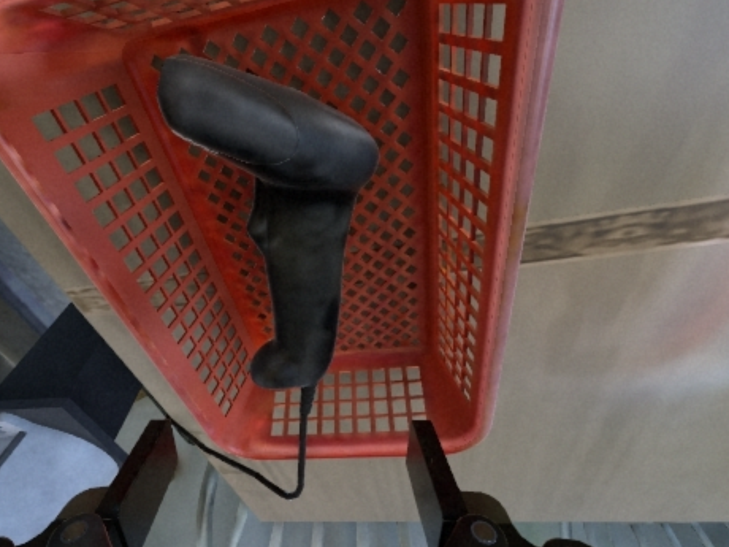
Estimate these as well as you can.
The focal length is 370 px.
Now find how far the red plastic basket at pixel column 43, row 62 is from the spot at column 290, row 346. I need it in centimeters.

15.6 centimeters

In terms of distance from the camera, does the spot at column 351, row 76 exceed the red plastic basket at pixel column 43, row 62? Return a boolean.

True

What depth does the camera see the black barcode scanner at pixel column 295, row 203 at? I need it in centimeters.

16.0 centimeters

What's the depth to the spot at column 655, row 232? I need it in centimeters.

24.3 centimeters

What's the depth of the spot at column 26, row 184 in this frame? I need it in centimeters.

12.5 centimeters

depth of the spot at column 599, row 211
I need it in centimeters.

23.3 centimeters

